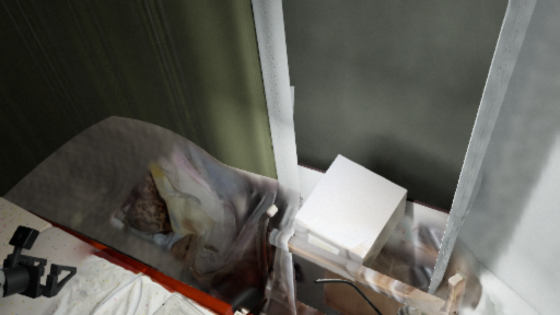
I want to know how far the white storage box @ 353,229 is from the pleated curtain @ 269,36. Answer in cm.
Straight line: 40.1 cm.
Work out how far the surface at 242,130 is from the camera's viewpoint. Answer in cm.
I'd say 84.0 cm.
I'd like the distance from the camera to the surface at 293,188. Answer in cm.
I'd estimate 83.6 cm.
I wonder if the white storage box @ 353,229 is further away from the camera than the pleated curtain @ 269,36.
yes
